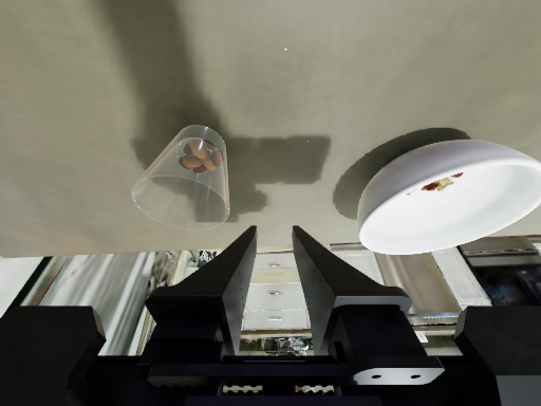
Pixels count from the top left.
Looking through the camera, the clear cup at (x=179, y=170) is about 14.0 cm away.
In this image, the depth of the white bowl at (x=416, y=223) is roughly 28.0 cm.
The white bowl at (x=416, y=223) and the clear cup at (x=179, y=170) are 30.7 cm apart.
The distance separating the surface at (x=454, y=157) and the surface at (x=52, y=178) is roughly 43.3 cm.
